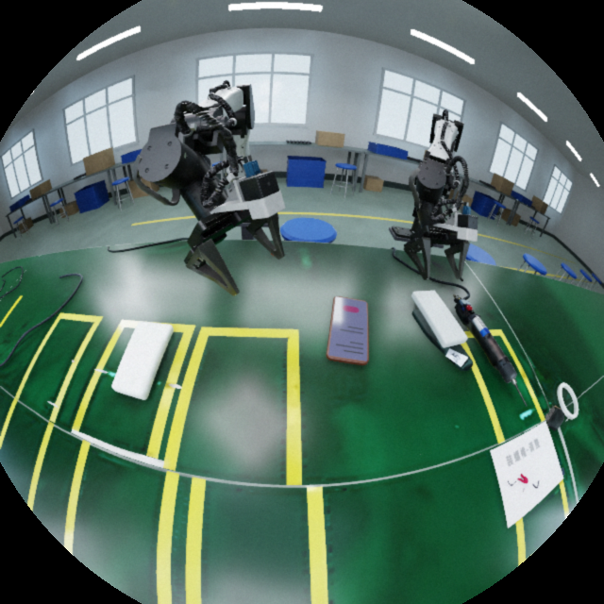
estimated 3D distance, the phone near (355,326) to the black electric screwdriver near (497,361) = 31.1 centimeters.
the black electric screwdriver near (497,361) depth (from camera) = 34.3 centimeters.
the dark case near (464,364) ↔ the white paper sheet near (508,463) distance = 21.9 centimeters.
Euclidean the white rectangular block near (144,346)–point (182,392) = 11.3 centimeters.
the dark case near (464,364) vs point (192,481) farther = The dark case near (464,364).
measured depth of point (231,290) = 29.0 centimeters.
camera range to point (94,398) = 27.1 centimeters.
lens-to-white rectangular block near (144,346) distance = 34.5 centimeters.
